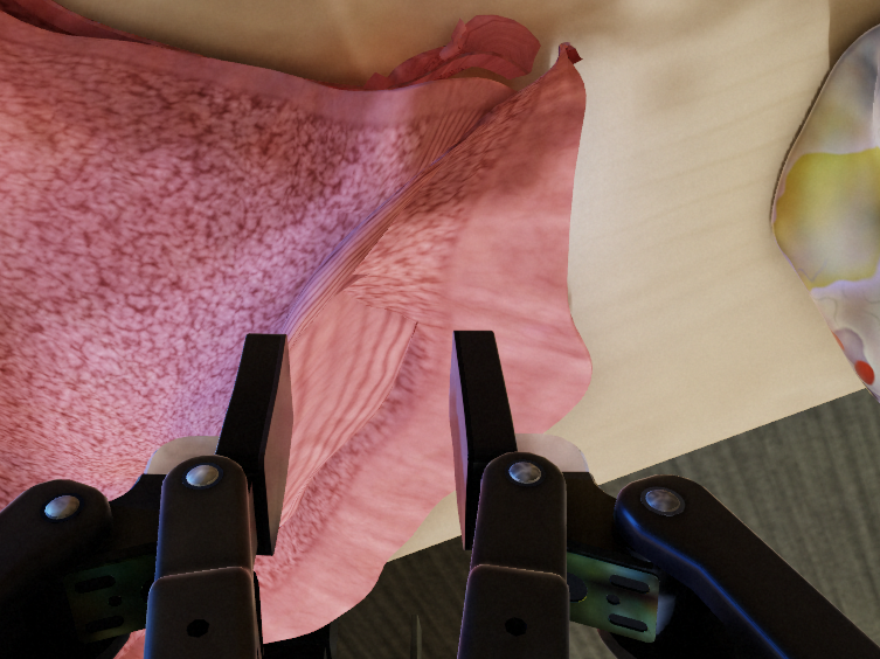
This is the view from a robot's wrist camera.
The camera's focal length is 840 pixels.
Operator: Tell me which is closer to the gripper: the surface at column 238, row 11 or the surface at column 549, row 245. Answer in a sentence.
Robot: The hand is nearer to either the surface at column 238, row 11 or the surface at column 549, row 245, and that one is the surface at column 549, row 245.
Operator: How far must the jaws travel forward to reach the level of the surface at column 676, row 94? Answer in a sentence.
Robot: Ignoring sideways offset, the surface at column 676, row 94 is ahead of the fingertips along the approach axis by 13.2 centimeters.
Operator: Measure how far the surface at column 676, row 94 sits above or below the gripper's centerline in the wrist view. Answer in a sentence.
Robot: In the wrist view, the vertical jog that puts the tool tip in line with the surface at column 676, row 94 is 1.9 centimeters up.
Operator: From the jaws, how far left or right is the surface at column 676, row 94? Answer in a sentence.
Robot: Laterally, the surface at column 676, row 94 lies away from the gripper tips by 9.7 centimeters to the right.
